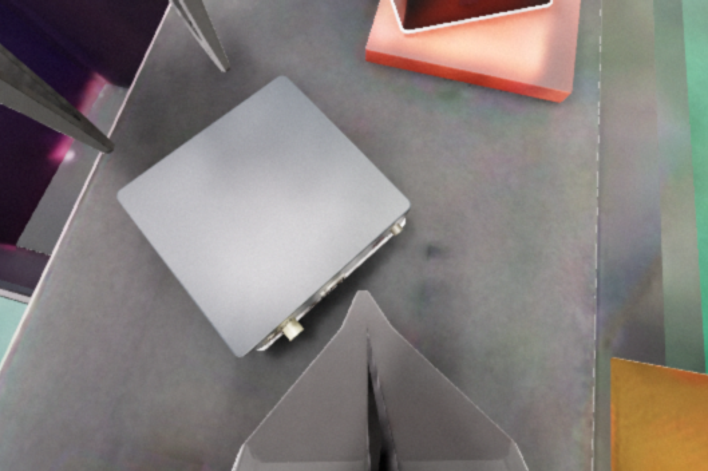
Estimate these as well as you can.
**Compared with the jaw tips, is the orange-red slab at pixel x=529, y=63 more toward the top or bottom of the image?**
top

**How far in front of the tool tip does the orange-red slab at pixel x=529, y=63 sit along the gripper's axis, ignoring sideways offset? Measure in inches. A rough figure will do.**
around 5 in

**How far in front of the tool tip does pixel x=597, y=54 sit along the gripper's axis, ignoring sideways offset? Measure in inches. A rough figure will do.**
around 5 in

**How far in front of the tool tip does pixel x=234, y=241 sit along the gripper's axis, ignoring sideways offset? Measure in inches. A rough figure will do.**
around 1 in

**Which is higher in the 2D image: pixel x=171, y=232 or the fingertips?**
pixel x=171, y=232

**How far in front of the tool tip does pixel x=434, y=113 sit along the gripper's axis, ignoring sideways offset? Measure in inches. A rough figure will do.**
around 4 in

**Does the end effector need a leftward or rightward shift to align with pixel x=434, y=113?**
right

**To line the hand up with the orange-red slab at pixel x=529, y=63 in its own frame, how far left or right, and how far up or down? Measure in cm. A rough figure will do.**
right by 11 cm, up by 9 cm

